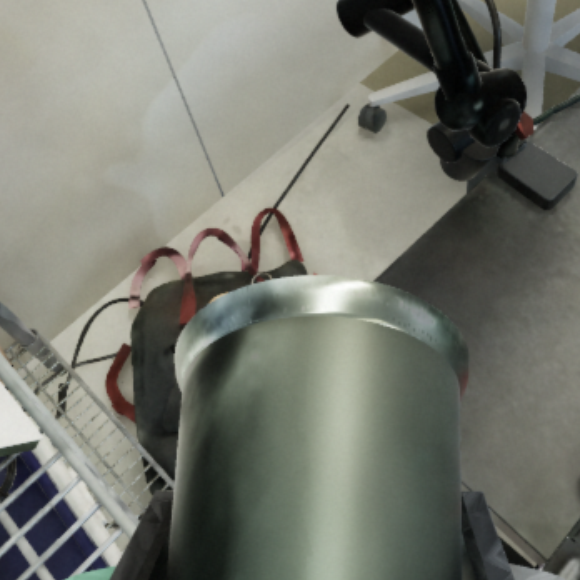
The z-distance from the camera to the metallic container at (300, 402) is 14.0 cm.
From the camera's viewpoint, the closer of the spot at pixel (182, 449) and the spot at pixel (520, 484) is the spot at pixel (182, 449).
The camera's distance to the spot at pixel (72, 495) comes out to 85.0 cm.
The distance from the camera to the spot at pixel (112, 354) is 127.1 cm.
Between the spot at pixel (420, 270) and the spot at pixel (574, 45), the more distant from the lens is the spot at pixel (574, 45).
